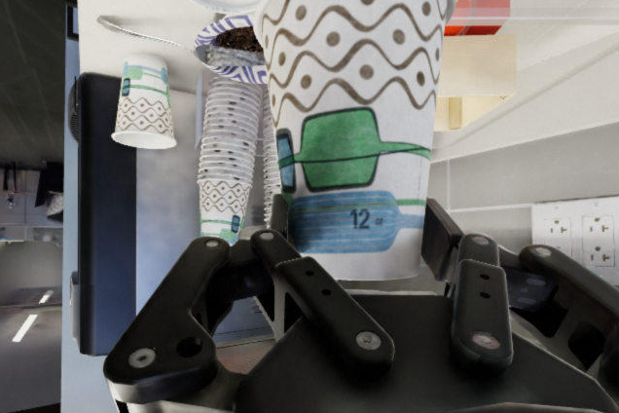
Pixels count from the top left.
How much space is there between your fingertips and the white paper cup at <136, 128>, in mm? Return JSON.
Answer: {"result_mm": 409}
